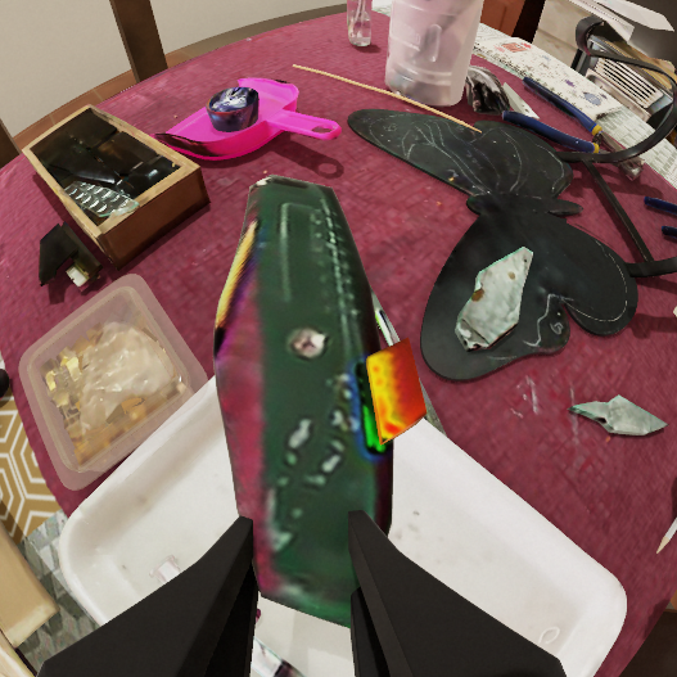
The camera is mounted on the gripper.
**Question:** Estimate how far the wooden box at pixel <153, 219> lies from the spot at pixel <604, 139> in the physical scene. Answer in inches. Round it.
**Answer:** 20

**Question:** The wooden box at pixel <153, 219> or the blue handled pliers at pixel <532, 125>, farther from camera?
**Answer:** blue handled pliers

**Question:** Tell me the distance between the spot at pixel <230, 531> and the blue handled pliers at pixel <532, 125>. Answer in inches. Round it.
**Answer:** 18

